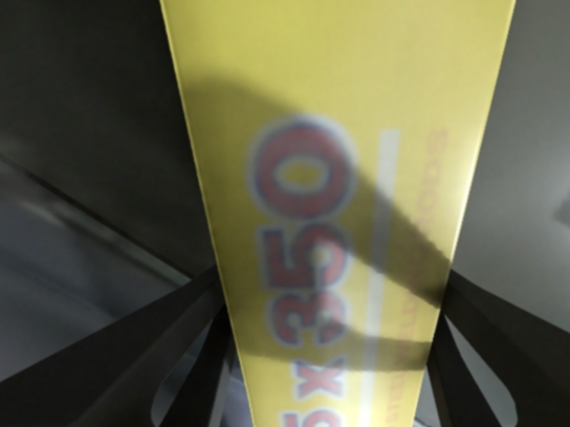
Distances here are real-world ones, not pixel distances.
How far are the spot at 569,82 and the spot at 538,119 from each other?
1.3 cm

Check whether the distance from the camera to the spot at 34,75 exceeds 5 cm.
Yes.

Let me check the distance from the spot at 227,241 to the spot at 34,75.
approx 8.6 cm

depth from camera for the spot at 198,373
That's 9.7 cm.

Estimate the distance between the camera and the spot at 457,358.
About 9.0 cm from the camera.

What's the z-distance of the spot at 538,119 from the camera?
It's 9.1 cm away.

